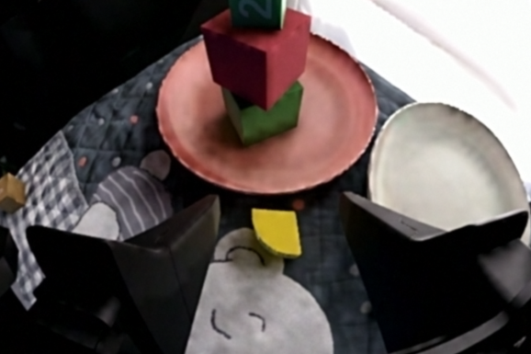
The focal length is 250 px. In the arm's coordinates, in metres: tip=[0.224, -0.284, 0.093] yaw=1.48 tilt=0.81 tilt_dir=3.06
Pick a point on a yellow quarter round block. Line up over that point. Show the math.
Yellow quarter round block: at (267, 231)
Spot straight below the gripper: (276, 226)
Error right in the image: about -0.006 m
Error up in the image: about -0.003 m
Image right, in the arm's axes = (cos(yaw), sin(yaw)) = (cos(1.48), sin(1.48)) = (0.091, 0.996)
Image up, in the arm's axes = (-sin(yaw), cos(yaw)) = (-0.996, 0.091)
Move = error right * image right + error up * image up = -0.006 * (0.091, 0.996) + (-0.003) * (-0.996, 0.091) = (0.002, -0.006) m
Target = tip + move = (0.224, -0.284) + (0.002, -0.006) = (0.226, -0.290) m
Distance to move = sqrt(0.002^2 + (-0.006)^2) = 0.006 m
Lined up already (within 0.02 m)? 0.006 < 0.02, so yes
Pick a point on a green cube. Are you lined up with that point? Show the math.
Green cube: at (255, 131)
Spot straight below the gripper: (276, 226)
Error right in the image: about -0.013 m
Error up in the image: about 0.075 m
Image right, in the arm's axes = (cos(yaw), sin(yaw)) = (cos(1.48), sin(1.48)) = (0.091, 0.996)
Image up, in the arm's axes = (-sin(yaw), cos(yaw)) = (-0.996, 0.091)
Move = error right * image right + error up * image up = -0.013 * (0.091, 0.996) + 0.075 * (-0.996, 0.091) = (-0.076, -0.006) m
Target = tip + move = (0.224, -0.284) + (-0.076, -0.006) = (0.148, -0.290) m
Distance to move = sqrt((-0.076)^2 + (-0.006)^2) = 0.076 m
Lined up (within 0.02 m)? 0.076 >= 0.02, so no
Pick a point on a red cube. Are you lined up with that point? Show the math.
Red cube: at (277, 60)
Spot straight below the gripper: (276, 226)
Error right in the image: about 0.002 m
Error up in the image: about 0.077 m
Image right, in the arm's axes = (cos(yaw), sin(yaw)) = (cos(1.48), sin(1.48)) = (0.091, 0.996)
Image up, in the arm's axes = (-sin(yaw), cos(yaw)) = (-0.996, 0.091)
Move = error right * image right + error up * image up = 0.002 * (0.091, 0.996) + 0.077 * (-0.996, 0.091) = (-0.077, 0.009) m
Target = tip + move = (0.224, -0.284) + (-0.077, 0.009) = (0.147, -0.275) m
Distance to move = sqrt((-0.077)^2 + 0.009^2) = 0.078 m
Lined up (within 0.02 m)? 0.078 >= 0.02, so no
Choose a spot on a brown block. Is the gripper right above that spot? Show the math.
Brown block: at (9, 196)
Spot straight below the gripper: (276, 226)
Error right in the image: about -0.271 m
Error up in the image: about 0.006 m
Image right, in the arm's axes = (cos(yaw), sin(yaw)) = (cos(1.48), sin(1.48)) = (0.091, 0.996)
Image up, in the arm's axes = (-sin(yaw), cos(yaw)) = (-0.996, 0.091)
Move = error right * image right + error up * image up = -0.271 * (0.091, 0.996) + 0.006 * (-0.996, 0.091) = (-0.031, -0.269) m
Target = tip + move = (0.224, -0.284) + (-0.031, -0.269) = (0.193, -0.553) m
Distance to move = sqrt((-0.031)^2 + (-0.269)^2) = 0.271 m
Lined up (within 0.02 m)? 0.271 >= 0.02, so no
